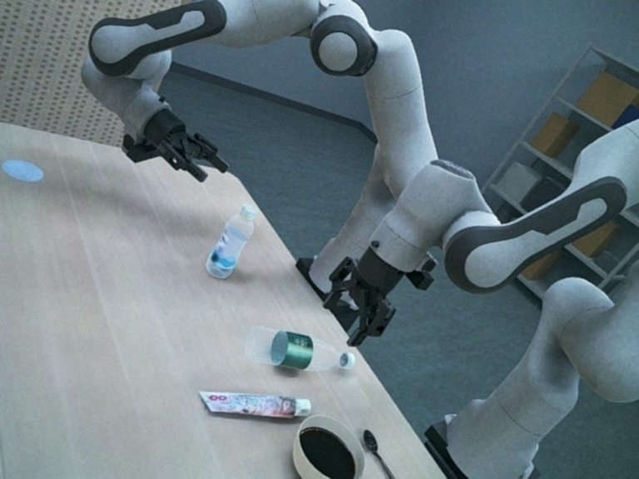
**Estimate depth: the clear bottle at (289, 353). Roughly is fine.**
~0.96 m

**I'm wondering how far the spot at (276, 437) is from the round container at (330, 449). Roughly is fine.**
~0.09 m

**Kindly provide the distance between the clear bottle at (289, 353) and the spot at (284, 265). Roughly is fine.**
~0.38 m

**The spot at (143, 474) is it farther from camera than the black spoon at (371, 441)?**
Nope

